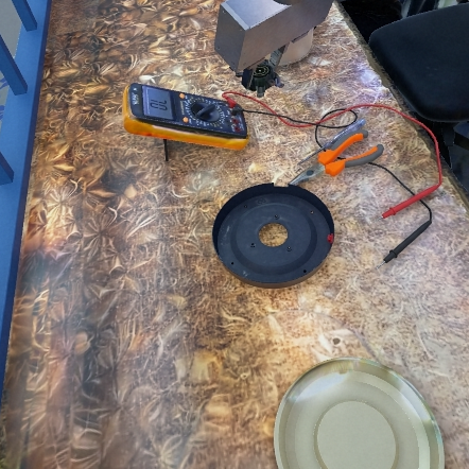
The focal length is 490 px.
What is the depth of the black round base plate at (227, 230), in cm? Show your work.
Physical size ≈ 15.6 cm
Edges: (212, 235), (334, 235)
Size in pixels = 334 − 212 = 122 px
Distance = focal length × physical size ÷ size in pixels = 490 × 15.6 ÷ 122 = 62.7 cm
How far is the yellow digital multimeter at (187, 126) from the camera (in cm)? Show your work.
Physical size ≈ 18.3 cm
Edges: (123, 118), (249, 135)
Size in pixels = √((249 − 123)² + (135 − 118)²) = 127 px
Distance = focal length × physical size ÷ size in pixels = 490 × 18.3 ÷ 127 = 70.6 cm
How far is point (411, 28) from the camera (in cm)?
172.6
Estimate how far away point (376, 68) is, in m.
0.86
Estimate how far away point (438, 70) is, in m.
1.55
